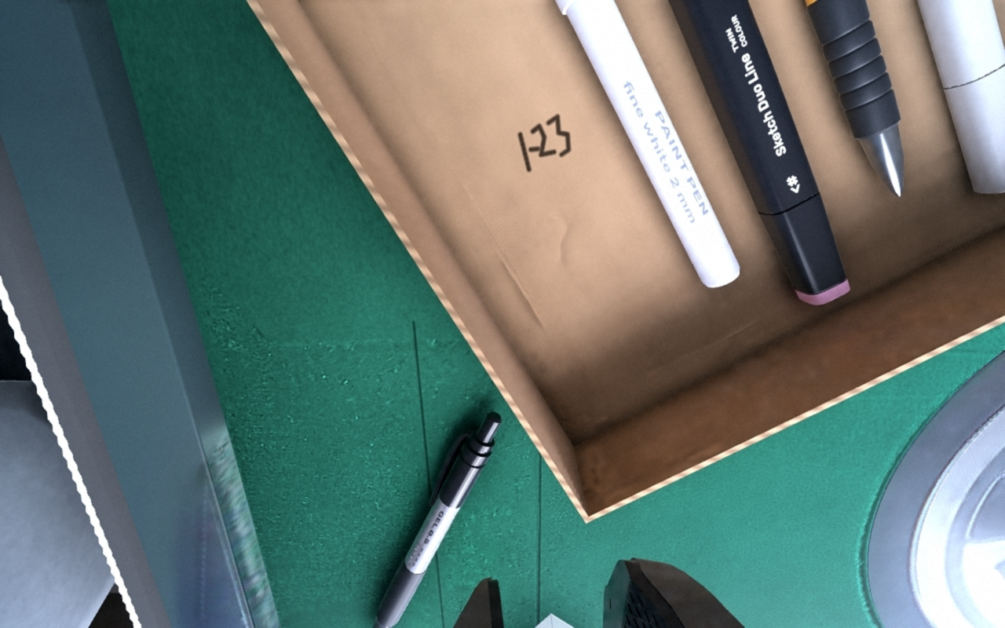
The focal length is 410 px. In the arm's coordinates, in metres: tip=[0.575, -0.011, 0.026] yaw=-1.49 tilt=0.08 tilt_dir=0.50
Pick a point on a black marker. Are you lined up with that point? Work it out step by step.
Black marker: pixel (791, 228)
Going straight down, the gripper lands at: (535, 416)
Gap right in the picture ~ 0.079 m
Gap up in the picture ~ 0.080 m
Picture right, in the arm's axes = (cos(yaw), sin(yaw)) = (cos(-1.49), sin(-1.49)) = (0.081, -0.997)
Picture up, in the arm's axes = (-sin(yaw), cos(yaw)) = (0.997, 0.081)
Move = gap right * picture right + gap up * picture up = 0.079 * (0.081, -0.997) + 0.080 * (0.997, 0.081) = (0.086, -0.072) m
New position = tip + move = (0.575, -0.011) + (0.086, -0.072) = (0.661, -0.083) m
Length of the move = sqrt(0.086**2 + (-0.072)**2) = 0.112 m
Lined up (within 0.02 m)? 0.112 >= 0.02, so no
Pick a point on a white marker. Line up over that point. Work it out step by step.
White marker: pixel (671, 163)
Going straight down, the gripper lands at: (535, 416)
Gap right in the picture ~ 0.039 m
Gap up in the picture ~ 0.099 m
Picture right, in the arm's axes = (cos(yaw), sin(yaw)) = (cos(-1.49), sin(-1.49)) = (0.081, -0.997)
Picture up, in the arm's axes = (-sin(yaw), cos(yaw)) = (0.997, 0.081)
Move = gap right * picture right + gap up * picture up = 0.039 * (0.081, -0.997) + 0.099 * (0.997, 0.081) = (0.102, -0.031) m
New position = tip + move = (0.575, -0.011) + (0.102, -0.031) = (0.677, -0.042) m
Length of the move = sqrt(0.102**2 + (-0.031)**2) = 0.107 m
Lined up already (within 0.02 m)? 0.107 >= 0.02, so no
